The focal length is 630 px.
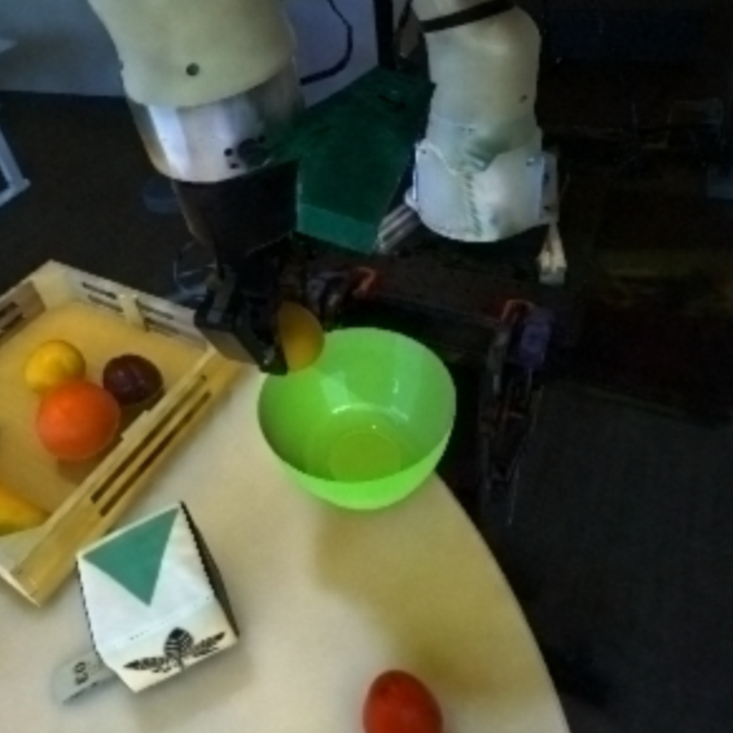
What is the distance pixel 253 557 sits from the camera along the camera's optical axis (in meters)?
0.507

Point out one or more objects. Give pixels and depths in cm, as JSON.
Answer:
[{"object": "yellow fruit", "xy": [298, 336], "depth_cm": 44.1}, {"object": "white cube", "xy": [139, 633], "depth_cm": 39.3}, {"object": "green bowl", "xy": [348, 444], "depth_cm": 56.8}]

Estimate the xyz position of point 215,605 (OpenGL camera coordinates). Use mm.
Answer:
(-98, -147, -412)

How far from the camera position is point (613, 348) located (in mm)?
682

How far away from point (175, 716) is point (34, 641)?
0.419 feet

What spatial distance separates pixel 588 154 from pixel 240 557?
736 mm

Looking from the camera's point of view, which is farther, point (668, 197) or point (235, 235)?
point (668, 197)

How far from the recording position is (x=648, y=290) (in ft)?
2.412

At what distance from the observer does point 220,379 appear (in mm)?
608

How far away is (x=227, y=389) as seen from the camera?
24.62 inches

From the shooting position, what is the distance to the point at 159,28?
23.5 cm

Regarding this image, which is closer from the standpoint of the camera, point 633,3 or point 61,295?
point 61,295

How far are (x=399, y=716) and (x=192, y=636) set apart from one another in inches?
5.19

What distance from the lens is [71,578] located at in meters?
0.504

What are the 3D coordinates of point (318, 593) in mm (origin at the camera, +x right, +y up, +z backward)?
(-39, -161, -487)

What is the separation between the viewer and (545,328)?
2.083 feet

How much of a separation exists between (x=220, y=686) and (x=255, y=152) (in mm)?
356
